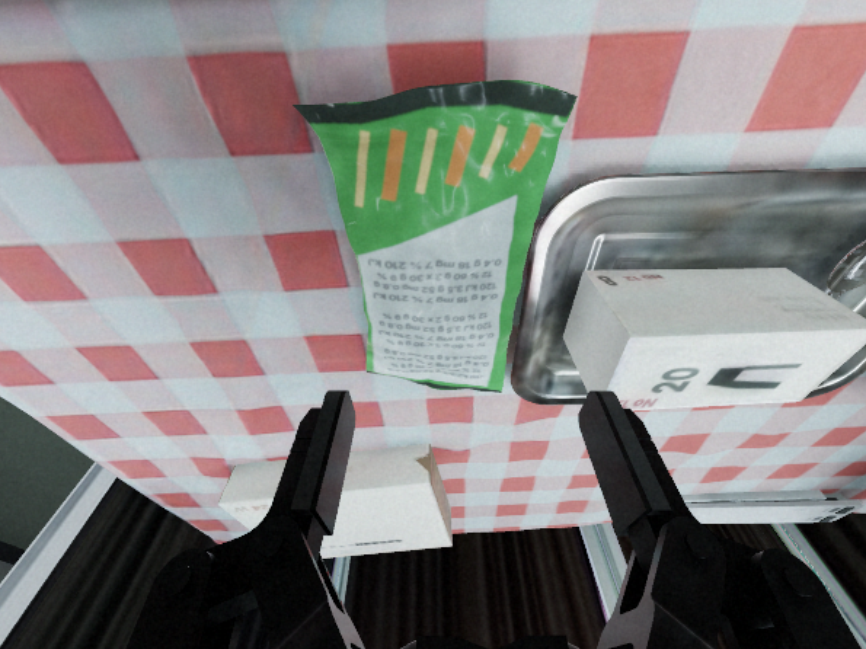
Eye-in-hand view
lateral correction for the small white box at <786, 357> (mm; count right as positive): +164
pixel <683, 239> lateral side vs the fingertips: right
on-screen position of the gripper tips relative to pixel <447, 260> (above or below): below
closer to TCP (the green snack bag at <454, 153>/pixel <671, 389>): green snack bag at <454, 153>
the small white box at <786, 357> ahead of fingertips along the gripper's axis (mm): 33
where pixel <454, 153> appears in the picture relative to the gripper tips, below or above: above
